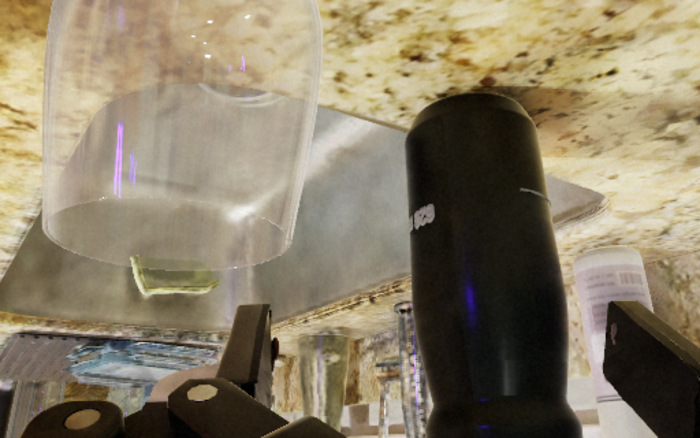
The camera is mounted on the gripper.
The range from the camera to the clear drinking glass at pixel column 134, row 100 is 14.6 centimetres.
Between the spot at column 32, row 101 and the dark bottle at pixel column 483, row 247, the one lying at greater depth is the spot at column 32, row 101.
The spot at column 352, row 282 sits 82.0 centimetres from the camera.
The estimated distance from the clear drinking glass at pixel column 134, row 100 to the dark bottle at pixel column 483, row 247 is 16.7 centimetres.
